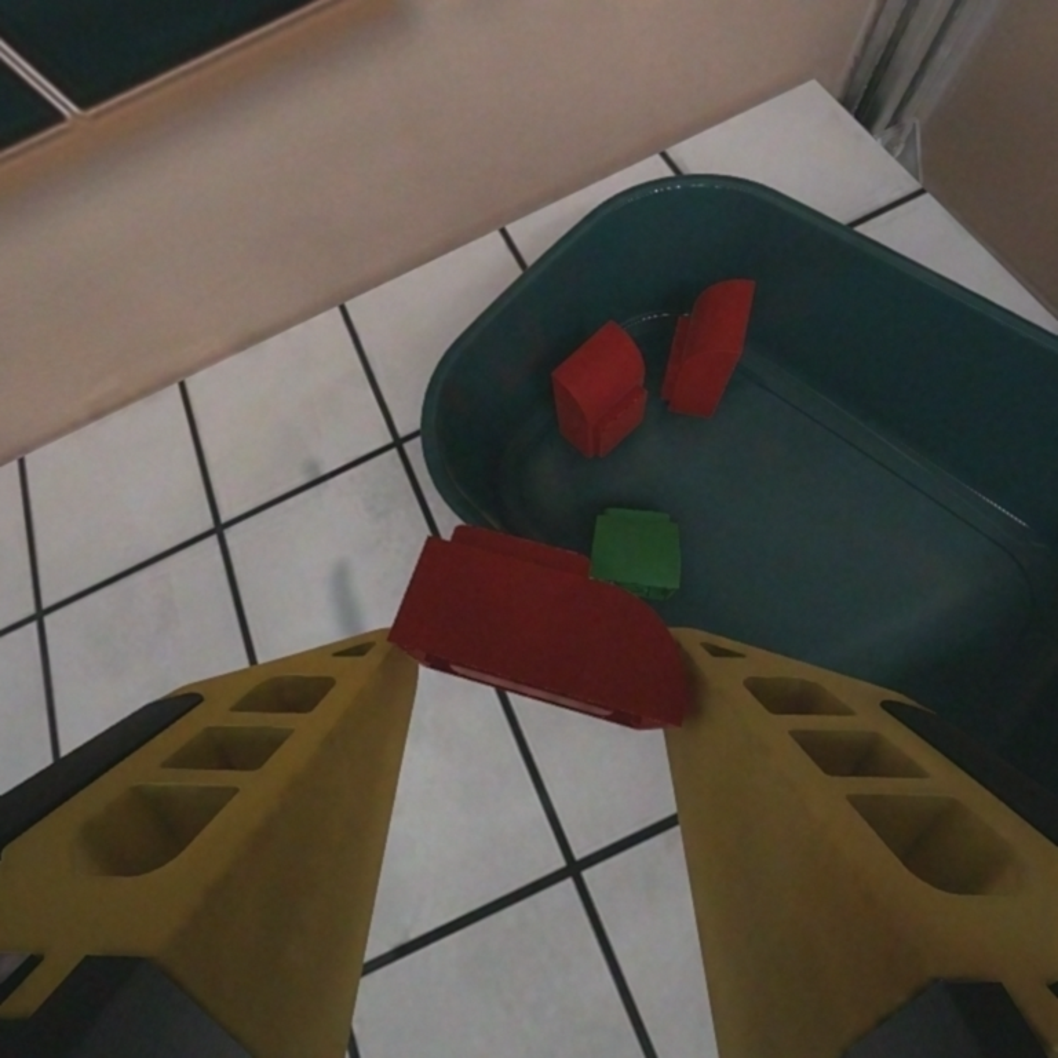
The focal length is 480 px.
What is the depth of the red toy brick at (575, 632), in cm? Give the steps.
Actual size: about 4.6 cm
Endpoints: (409, 583), (683, 664)
Size in pixels = sqrt((683 - 409)^2 + (664 - 583)^2) = 286 px
Depth = focal length * actual size / size in pixels = 480 * 4.6 / 286 = 7.7 cm
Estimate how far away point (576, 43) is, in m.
0.21
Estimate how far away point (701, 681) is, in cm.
7.2
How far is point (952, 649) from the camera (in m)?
0.18
